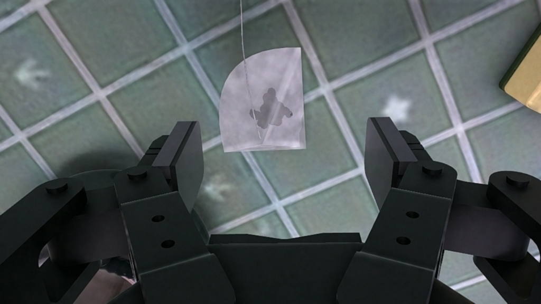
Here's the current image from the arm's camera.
Input: How far are you from pixel (119, 88)? Measure from the fingertips. A rough figure will do. Use a full sentence.
Output: From the end effector fingertips to pixel (119, 88) it is 0.10 m.
Input: Sideways distance, fingertips to pixel (457, 17)? A rough figure will do. Use a full sentence.
Output: With respect to the gripper tips, the lateral displacement of pixel (457, 17) is 0.08 m to the right.
Input: Need the left-right offset of pixel (330, 102) wrt the fingertips. A rough figure will do. Use a full sentence.
Output: The left/right displacement of pixel (330, 102) relative to the tool tip is 0.02 m to the right.
Input: gripper pushed 0.1 m where it points... still short of pixel (330, 102)? Write 1 for yes and 0 for no.
Output: 0
Input: What's the z-distance of pixel (457, 17) from the camera? A rough figure will do. Use a full sentence.
Output: The distance from the camera to pixel (457, 17) is 0.20 m.
